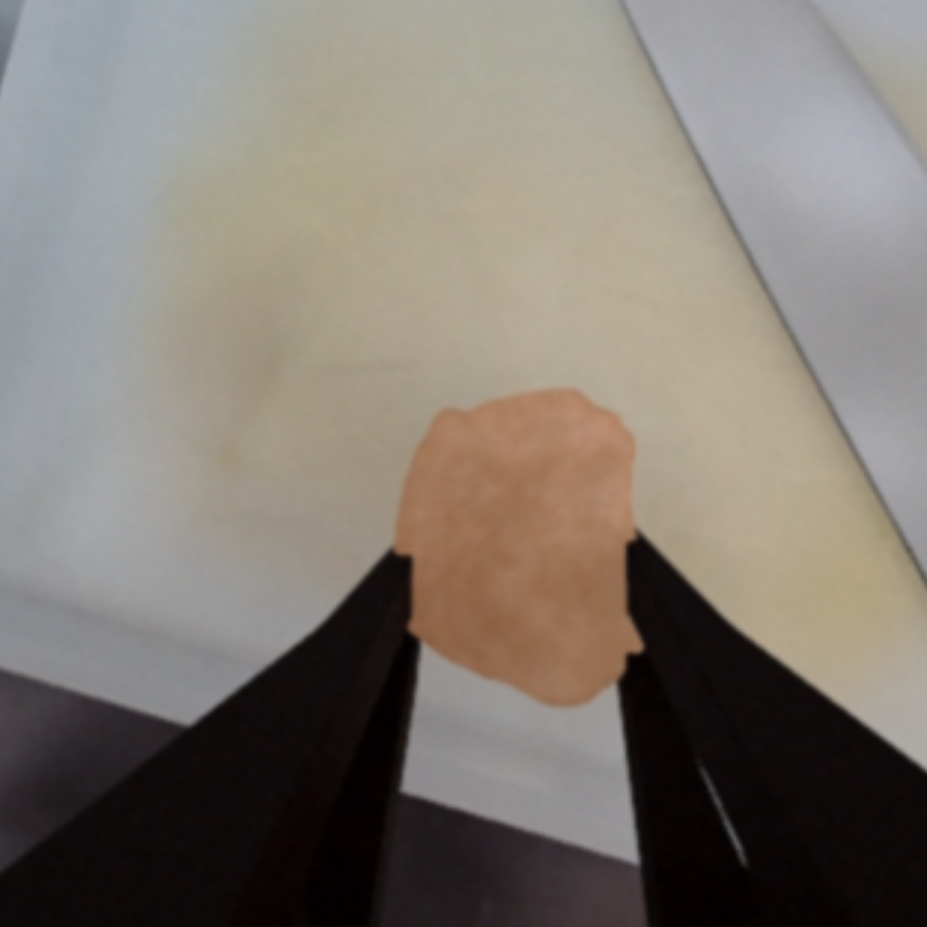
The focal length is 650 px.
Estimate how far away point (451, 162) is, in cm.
15.0
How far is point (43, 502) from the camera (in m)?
0.153
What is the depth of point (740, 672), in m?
0.068
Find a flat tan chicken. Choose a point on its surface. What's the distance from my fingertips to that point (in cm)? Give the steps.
Where the fingertips would meet: pixel (518, 558), depth ≈ 11.5 cm
Flat tan chicken: pixel (526, 564), depth ≈ 10.5 cm
Ahead = object depth − fingertip depth = 10.5 − 11.5 = -1.0 cm
Right of the fingertips ≈ 0.1 cm
Down from the fingertips ≈ -0.1 cm
Total distance = √(ahead² + right² + down²) = √((-1.0)² + 0.1² + (-0.1)²) = 1.0 cm
